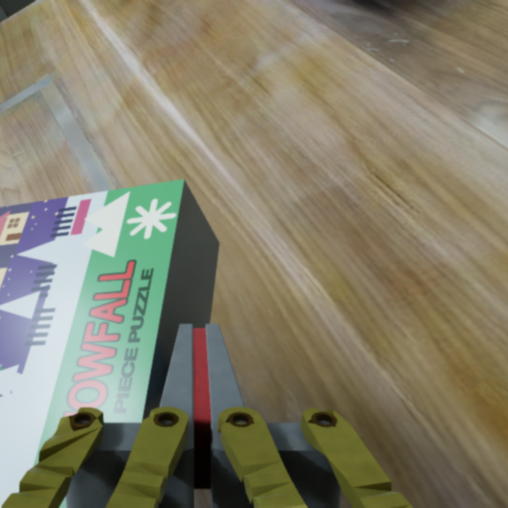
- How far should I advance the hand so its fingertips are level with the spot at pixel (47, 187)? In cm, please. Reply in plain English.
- 36.8 centimetres ahead.
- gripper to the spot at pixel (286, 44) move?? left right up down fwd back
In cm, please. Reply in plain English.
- Head 9.2 centimetres to the right, 13.1 centimetres up and 40.6 centimetres forward.
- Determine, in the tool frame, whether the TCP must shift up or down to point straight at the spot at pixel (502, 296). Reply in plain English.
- In the tool frame, pointing straight at the spot at pixel (502, 296) requires the gripper to move down.
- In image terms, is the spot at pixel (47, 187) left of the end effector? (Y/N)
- Y.
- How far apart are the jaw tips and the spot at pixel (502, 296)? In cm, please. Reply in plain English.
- About 23.4 centimetres straight-line.
